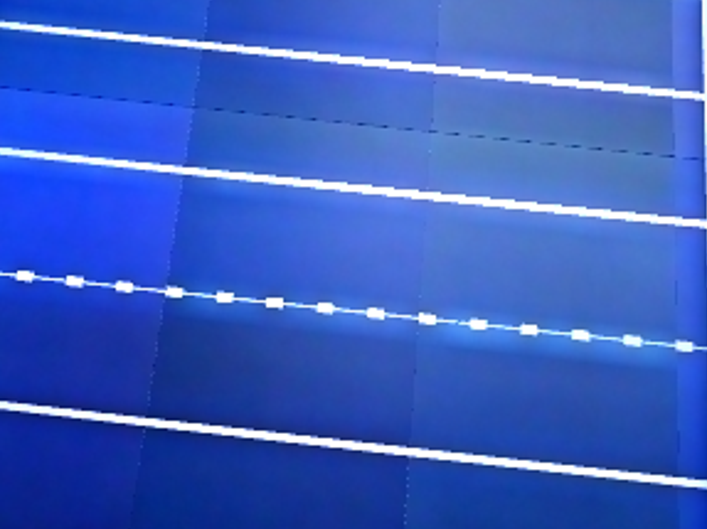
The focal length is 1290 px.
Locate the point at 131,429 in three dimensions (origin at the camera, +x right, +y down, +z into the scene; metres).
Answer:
(-0.029, 0.021, 0.169)

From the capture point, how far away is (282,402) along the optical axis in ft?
0.560

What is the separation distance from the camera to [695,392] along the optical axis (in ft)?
0.571

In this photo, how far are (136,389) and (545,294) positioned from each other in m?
0.056

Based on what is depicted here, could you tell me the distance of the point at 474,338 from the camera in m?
0.175

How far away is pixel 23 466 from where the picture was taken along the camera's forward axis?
16.6 cm

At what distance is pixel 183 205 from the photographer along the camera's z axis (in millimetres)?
179

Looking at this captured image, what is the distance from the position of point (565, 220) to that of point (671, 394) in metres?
0.027

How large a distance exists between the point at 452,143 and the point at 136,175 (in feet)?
0.147

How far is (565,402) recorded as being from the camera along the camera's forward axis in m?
0.173

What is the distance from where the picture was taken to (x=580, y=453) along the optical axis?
171mm

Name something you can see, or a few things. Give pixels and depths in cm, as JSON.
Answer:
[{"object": "blue solar cell panel", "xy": [420, 291], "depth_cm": 17.7}]

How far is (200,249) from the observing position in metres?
0.177

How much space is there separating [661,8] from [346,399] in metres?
0.076

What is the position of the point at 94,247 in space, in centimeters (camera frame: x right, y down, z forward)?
(-3.6, -0.2, 17.6)
